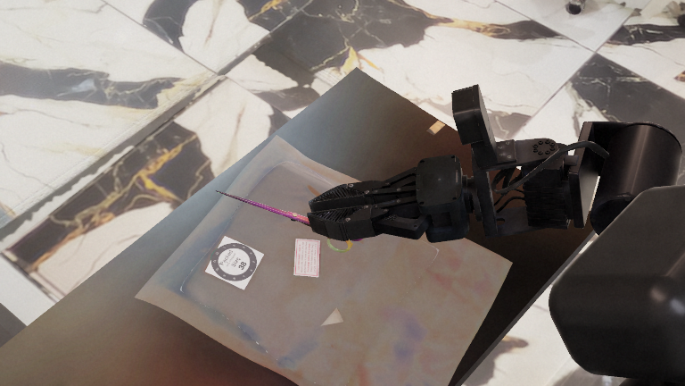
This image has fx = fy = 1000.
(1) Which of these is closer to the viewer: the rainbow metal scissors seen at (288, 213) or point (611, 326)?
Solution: point (611, 326)
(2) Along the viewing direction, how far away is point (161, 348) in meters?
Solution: 1.112
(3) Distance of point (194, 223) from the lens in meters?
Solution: 1.218
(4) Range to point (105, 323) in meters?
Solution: 1.128
